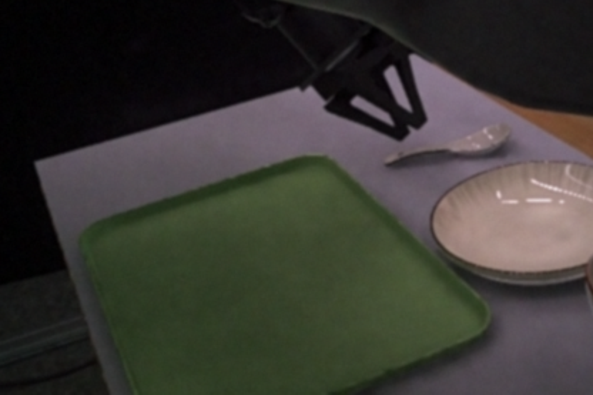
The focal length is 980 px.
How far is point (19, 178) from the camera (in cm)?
205.5
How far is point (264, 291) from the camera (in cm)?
82.9
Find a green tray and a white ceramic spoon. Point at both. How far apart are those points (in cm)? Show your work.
Green tray: pixel (188, 268), depth ≈ 88.0 cm
White ceramic spoon: pixel (492, 133), depth ≈ 102.8 cm
Offset in the image plane ≈ 31.4 cm
Depth offset = 102.8 − 88.0 = 14.8 cm
Total distance = √(offset in the image plane² + depth offset²) = √(31.4² + 14.8²) = 34.7 cm
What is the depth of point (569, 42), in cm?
39.8
